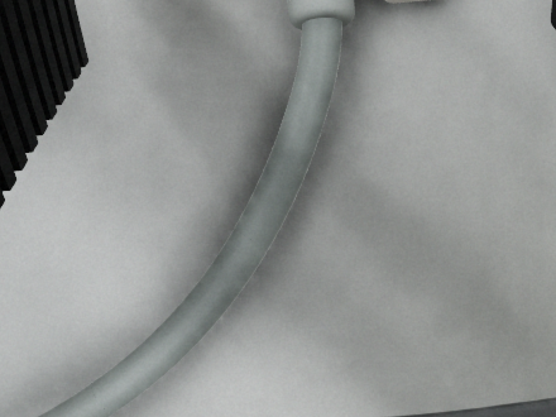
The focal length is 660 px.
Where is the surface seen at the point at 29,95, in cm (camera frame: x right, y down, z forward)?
(-3.2, -1.4, 8.0)

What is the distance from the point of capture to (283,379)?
4.80 inches

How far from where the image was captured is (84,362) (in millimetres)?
125

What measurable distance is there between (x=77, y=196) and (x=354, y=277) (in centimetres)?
5.6

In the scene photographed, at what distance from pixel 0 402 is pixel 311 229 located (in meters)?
0.075

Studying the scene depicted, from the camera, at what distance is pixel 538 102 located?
0.119 m

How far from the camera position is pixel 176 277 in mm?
124

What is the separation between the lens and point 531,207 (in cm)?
11.9

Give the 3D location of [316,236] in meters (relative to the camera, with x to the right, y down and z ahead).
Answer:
(0.007, 0.005, 0.122)

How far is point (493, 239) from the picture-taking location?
4.70 inches

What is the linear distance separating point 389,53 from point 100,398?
83 mm

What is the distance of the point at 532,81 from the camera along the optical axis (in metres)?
0.119

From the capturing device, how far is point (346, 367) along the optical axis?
12.1cm

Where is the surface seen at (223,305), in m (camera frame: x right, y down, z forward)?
(-0.009, 0.016, 0.108)

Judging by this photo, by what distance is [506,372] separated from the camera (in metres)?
0.118
